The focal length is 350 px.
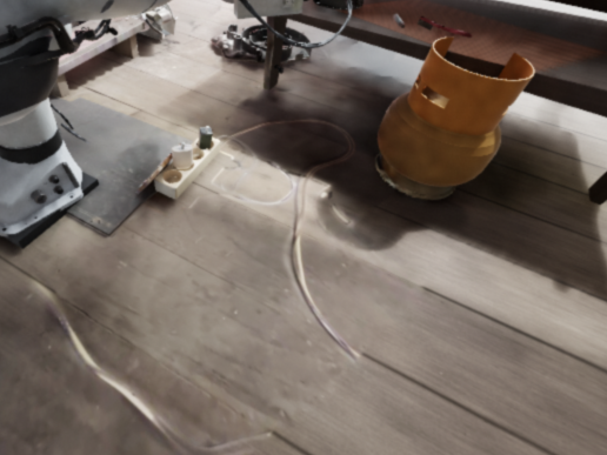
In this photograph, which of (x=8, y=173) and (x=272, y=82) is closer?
(x=8, y=173)

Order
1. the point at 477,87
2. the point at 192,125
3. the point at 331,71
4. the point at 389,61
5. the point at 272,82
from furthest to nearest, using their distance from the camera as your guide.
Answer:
the point at 389,61, the point at 331,71, the point at 272,82, the point at 192,125, the point at 477,87

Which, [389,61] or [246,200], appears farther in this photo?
[389,61]

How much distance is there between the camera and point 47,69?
0.809 feet

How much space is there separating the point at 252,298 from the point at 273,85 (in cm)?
77.8

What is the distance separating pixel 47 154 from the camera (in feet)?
1.892

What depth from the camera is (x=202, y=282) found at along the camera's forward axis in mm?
642

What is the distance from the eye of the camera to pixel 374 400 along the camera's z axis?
1.968 ft

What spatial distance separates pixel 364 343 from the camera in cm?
65.3

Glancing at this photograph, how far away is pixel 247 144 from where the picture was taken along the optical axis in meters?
0.925

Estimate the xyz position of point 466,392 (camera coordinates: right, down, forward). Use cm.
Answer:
(23.7, 25.6, 64.9)

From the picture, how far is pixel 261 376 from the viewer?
1.877 feet

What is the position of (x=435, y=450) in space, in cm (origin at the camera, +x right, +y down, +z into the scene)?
(16.9, 31.4, 58.1)

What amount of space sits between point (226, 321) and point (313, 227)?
0.945ft

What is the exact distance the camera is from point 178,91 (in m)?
1.018

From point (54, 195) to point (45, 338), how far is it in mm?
287

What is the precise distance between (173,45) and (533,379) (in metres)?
1.383

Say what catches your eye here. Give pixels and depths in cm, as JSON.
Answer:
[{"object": "orange gas bottle", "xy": [454, 121], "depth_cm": 77.2}, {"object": "cream rectangular block", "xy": [173, 182], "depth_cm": 74.4}]
